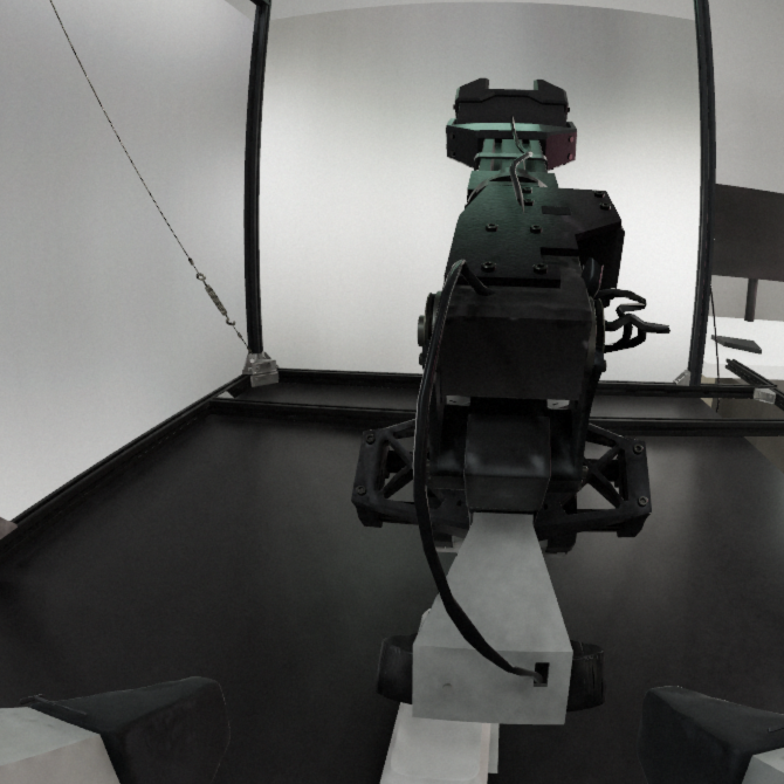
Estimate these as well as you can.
**How far forward of the tool tip is the surface at (126, 650), along the tool axis in millimetres? Just the number.**
181

**How far forward of the tool tip is the surface at (494, 370), along the tool axis in millimetres? Just the number.**
92

**How far forward of the tool tip is the surface at (461, 93), along the tool axis in millimetres? Just the number.**
345

**How far across, left or right, is the surface at (461, 93) from the jaws in millimetres?**
right by 5

**Is the arm lined up on the surface at (494, 370), give or take 33 millimeters?**
no

**Determine if the surface at (126, 650) is positioned left of the end effector.**
yes

